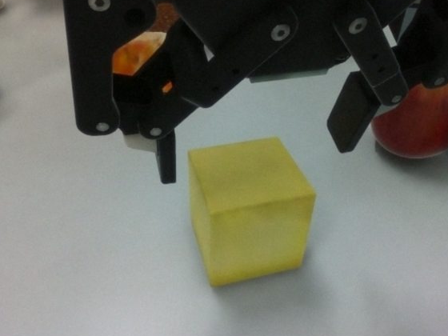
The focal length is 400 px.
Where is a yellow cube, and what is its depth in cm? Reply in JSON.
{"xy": [238, 227], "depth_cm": 21.7}
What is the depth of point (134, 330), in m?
0.223
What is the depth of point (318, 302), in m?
0.238
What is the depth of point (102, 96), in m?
0.126
